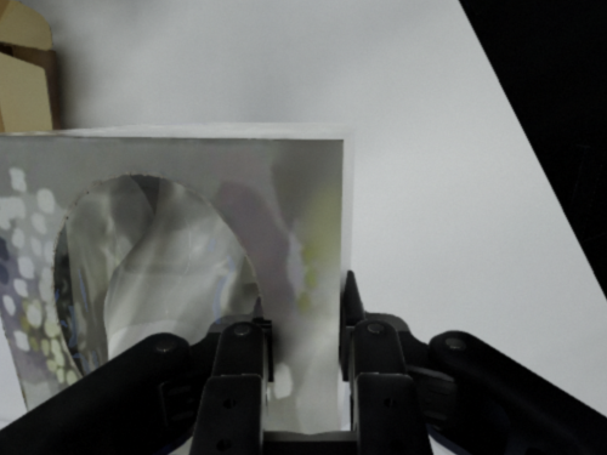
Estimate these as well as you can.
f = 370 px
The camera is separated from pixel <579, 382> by 0.38 m.
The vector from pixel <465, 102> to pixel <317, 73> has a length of 0.13 m.
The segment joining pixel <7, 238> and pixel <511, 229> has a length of 0.36 m.
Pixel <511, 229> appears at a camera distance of 0.34 m.
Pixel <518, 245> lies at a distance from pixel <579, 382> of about 0.17 m.
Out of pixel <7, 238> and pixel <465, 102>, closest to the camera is pixel <7, 238>.
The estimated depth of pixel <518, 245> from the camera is 0.35 m.
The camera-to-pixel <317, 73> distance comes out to 0.32 m.
